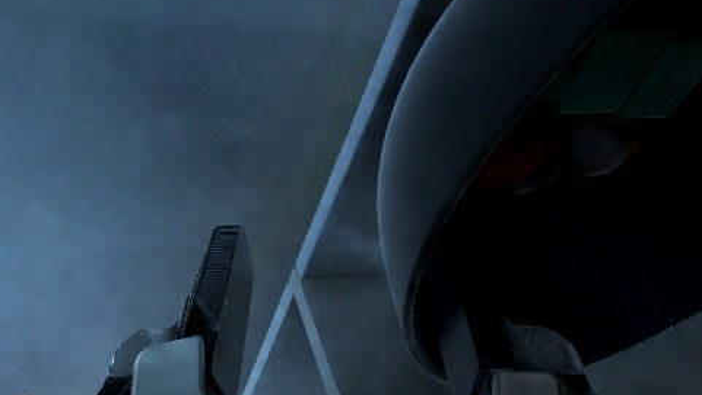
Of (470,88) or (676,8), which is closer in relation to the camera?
(470,88)

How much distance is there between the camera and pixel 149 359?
6.9 cm

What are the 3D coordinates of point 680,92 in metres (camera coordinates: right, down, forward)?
(0.102, -0.032, 0.147)

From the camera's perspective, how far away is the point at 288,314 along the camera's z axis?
20.2cm

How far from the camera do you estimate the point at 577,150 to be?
0.167 metres

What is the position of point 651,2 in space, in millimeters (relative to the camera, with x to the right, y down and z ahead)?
(97, -63, 154)

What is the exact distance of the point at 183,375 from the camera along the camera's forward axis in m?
0.067

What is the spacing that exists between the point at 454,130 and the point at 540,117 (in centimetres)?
8.2

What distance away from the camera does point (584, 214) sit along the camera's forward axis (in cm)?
20.1

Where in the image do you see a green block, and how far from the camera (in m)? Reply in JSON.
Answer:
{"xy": [656, 96], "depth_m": 0.144}

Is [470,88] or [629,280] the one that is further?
[629,280]

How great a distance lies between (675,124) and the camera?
18.6 cm

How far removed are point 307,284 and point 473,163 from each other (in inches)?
5.02

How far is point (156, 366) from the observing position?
68mm

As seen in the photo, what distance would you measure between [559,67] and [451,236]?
43 millimetres

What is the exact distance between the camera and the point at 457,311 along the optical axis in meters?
0.090

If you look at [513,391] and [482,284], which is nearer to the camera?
[513,391]
